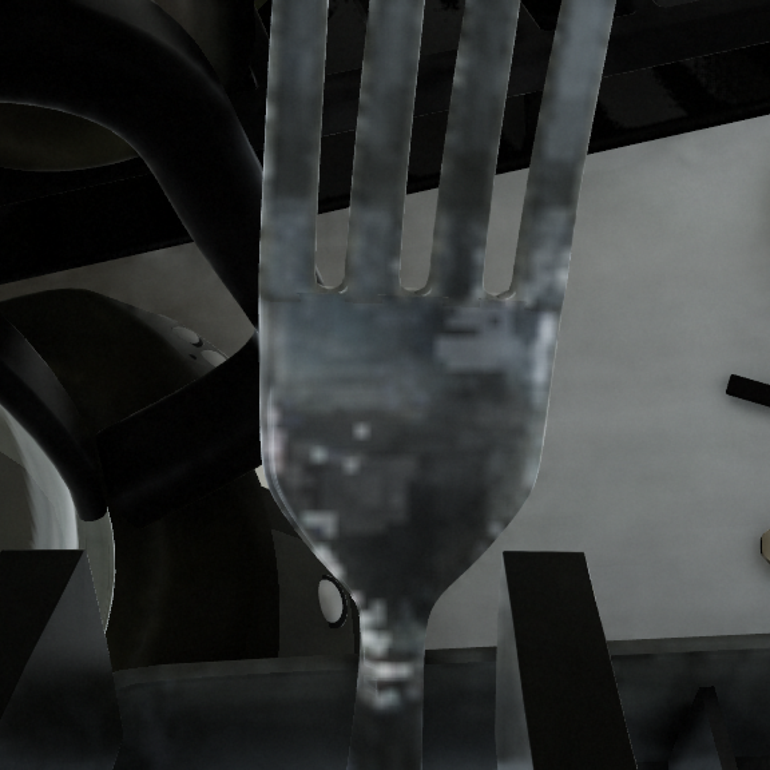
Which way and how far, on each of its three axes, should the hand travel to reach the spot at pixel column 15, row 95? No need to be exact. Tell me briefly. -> Head 2 in left, 1 in up and 3 in forward.
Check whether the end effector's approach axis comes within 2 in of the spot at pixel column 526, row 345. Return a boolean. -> true
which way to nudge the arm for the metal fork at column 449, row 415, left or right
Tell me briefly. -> My answer: right.
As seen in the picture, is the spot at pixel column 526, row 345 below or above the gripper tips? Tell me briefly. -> The spot at pixel column 526, row 345 appears above the gripper tips in the picture.
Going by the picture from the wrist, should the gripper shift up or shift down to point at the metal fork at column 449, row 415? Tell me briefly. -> The gripper should go up.
